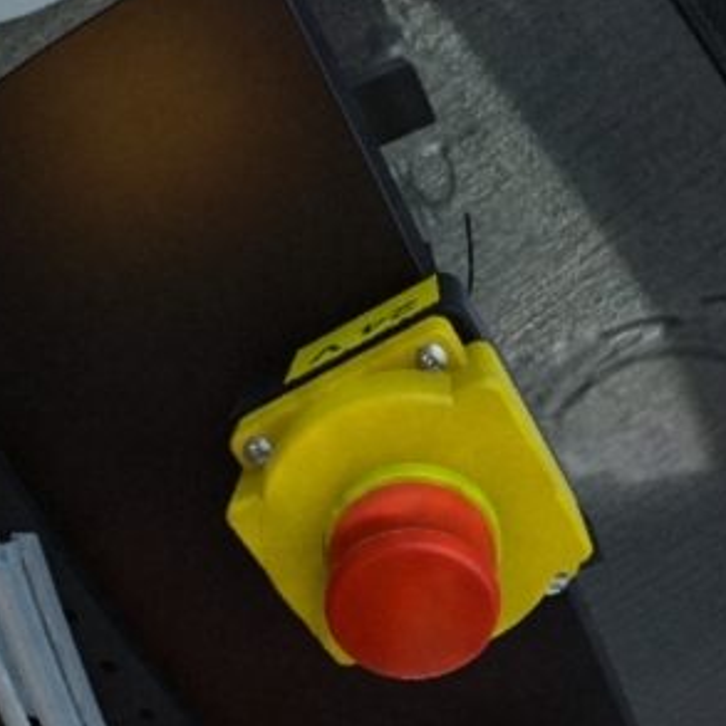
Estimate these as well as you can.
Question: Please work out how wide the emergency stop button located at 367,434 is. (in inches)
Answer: Best guess: 2.9 in.

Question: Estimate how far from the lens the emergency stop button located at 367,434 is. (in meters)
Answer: The emergency stop button located at 367,434 sits about 0.181 m away.

